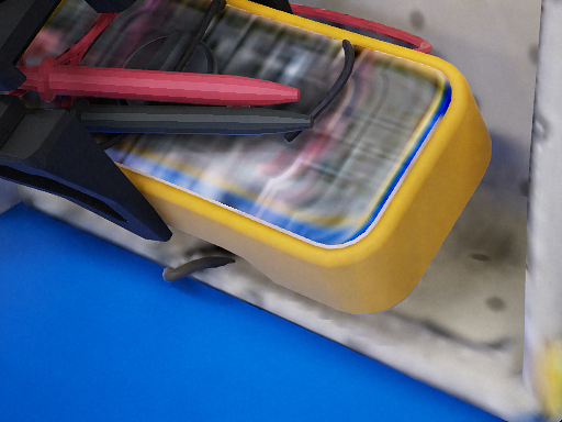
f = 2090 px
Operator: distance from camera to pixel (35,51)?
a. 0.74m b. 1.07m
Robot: a. 0.74m
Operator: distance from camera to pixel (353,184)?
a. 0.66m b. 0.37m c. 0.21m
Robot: a. 0.66m
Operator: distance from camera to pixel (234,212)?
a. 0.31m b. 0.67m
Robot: b. 0.67m
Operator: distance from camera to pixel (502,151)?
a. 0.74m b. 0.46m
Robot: a. 0.74m
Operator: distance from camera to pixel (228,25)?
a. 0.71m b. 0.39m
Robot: a. 0.71m
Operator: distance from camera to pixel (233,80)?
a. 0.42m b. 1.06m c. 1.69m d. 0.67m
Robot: d. 0.67m
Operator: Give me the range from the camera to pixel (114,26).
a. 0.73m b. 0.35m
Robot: a. 0.73m
